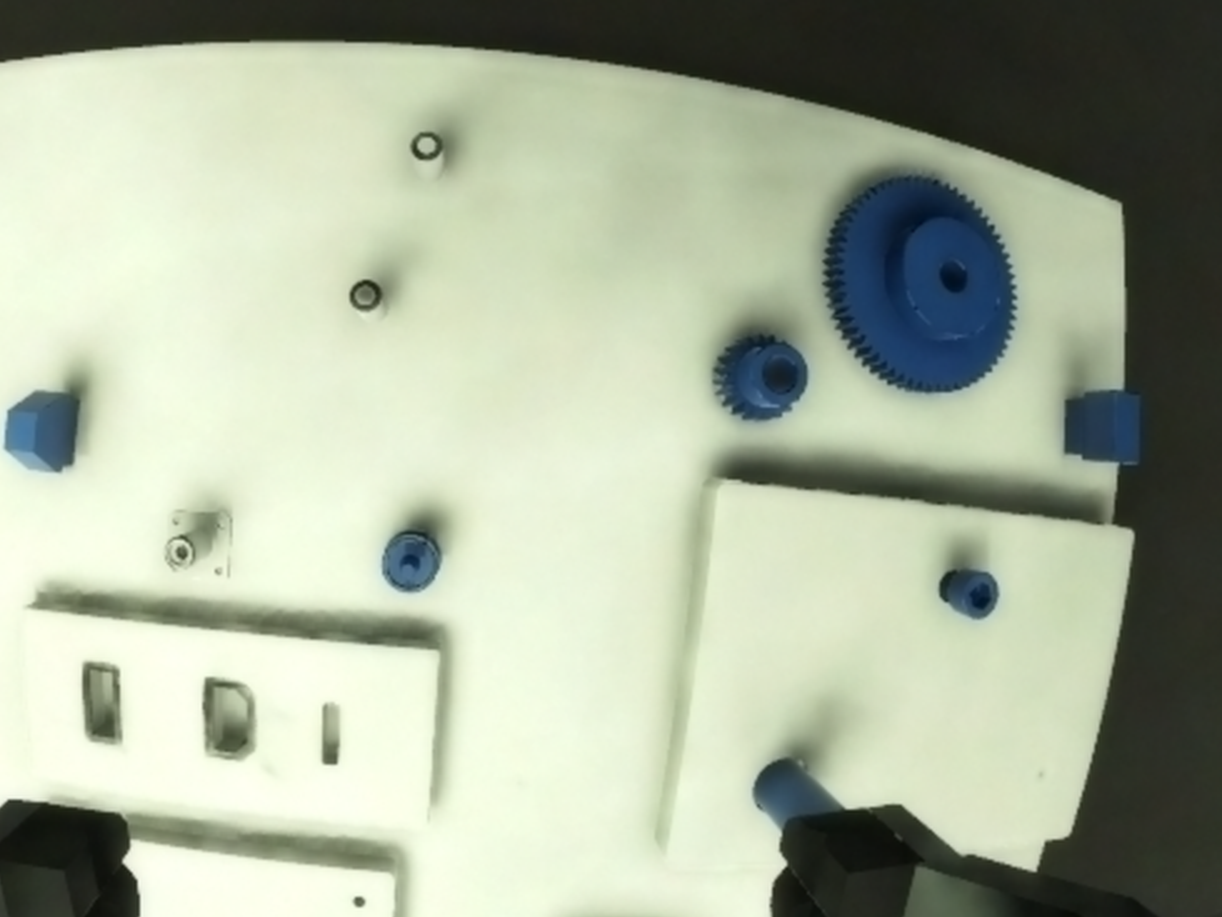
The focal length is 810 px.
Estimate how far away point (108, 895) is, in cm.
8.0
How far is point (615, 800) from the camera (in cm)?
21.9
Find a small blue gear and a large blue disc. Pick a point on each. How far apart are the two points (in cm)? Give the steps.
Small blue gear: at (760, 393), depth ≈ 18.7 cm
Large blue disc: at (900, 321), depth ≈ 19.8 cm
Difference in the image plane ≈ 5.2 cm
Depth difference = 19.8 - 18.7 = 1.1 cm
Distance = sqrt(difference in the image plane^2 + depth difference^2) = sqrt(5.2^2 + 1.1^2) = 5.3 cm
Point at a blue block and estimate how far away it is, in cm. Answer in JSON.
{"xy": [31, 428], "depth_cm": 17.4}
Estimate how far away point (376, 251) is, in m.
0.20
